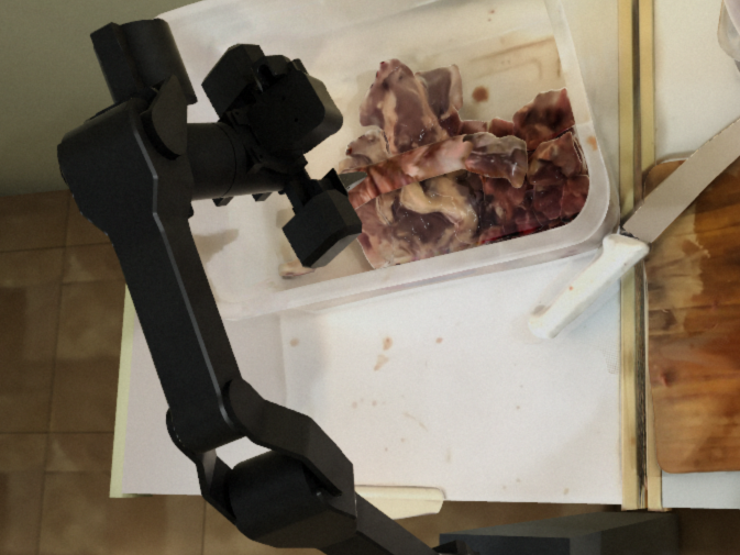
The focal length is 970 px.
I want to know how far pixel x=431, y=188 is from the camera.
roughly 1.036 m
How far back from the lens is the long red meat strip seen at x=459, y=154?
roughly 0.989 m
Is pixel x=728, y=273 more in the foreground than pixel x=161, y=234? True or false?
false
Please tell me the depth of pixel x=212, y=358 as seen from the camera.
roughly 0.627 m
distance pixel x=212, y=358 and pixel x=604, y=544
roughly 0.644 m
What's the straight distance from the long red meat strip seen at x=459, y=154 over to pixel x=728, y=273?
roughly 0.292 m
